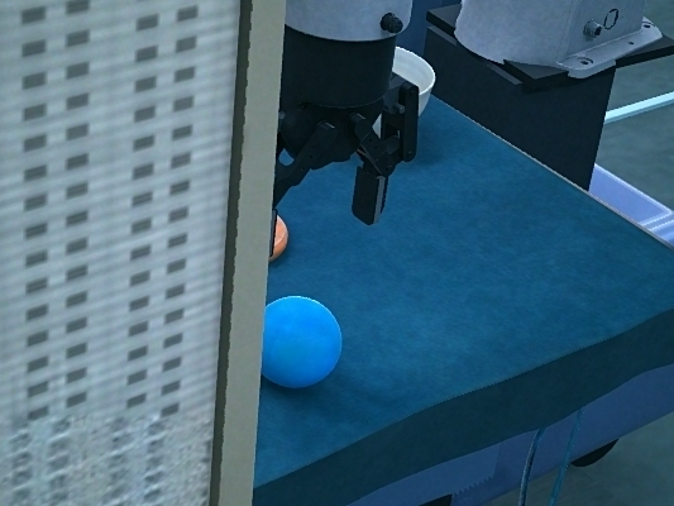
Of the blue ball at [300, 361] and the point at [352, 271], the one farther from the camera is the point at [352, 271].
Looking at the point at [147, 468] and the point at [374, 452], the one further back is the point at [374, 452].
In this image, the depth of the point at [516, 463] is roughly 197.8 cm.
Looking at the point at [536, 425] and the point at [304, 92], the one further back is the point at [536, 425].
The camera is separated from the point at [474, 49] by 162.4 cm.
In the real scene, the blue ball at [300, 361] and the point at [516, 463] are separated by 92.8 cm, point to point.
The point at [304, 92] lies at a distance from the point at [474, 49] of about 64.6 cm.
